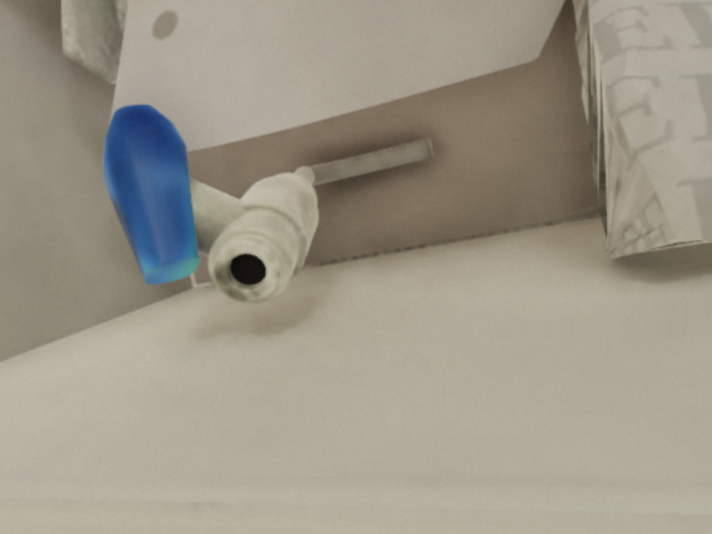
Operator: Find the distance between the spot at pixel x=136, y=300 and the camera. Give it in cm. A rough figure will do. Format: JSON
Robot: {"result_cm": 21}
Operator: In three-dimensional space, how far apart are the spot at pixel x=136, y=300 and the spot at pixel x=636, y=40 in cm? A rough figure will do. Format: JSON
Robot: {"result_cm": 18}
Operator: Let me know the depth of the spot at pixel x=149, y=392. Give it in cm. A rough figure will do. Format: JSON
Robot: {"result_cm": 9}
Operator: Say the depth of the spot at pixel x=222, y=343. Give it in cm. A rough figure will do. Format: JSON
Robot: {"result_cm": 12}
Operator: Where along the depth axis is the spot at pixel x=532, y=168, counting from the camera in cm? A rough figure will do. Format: JSON
Robot: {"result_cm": 18}
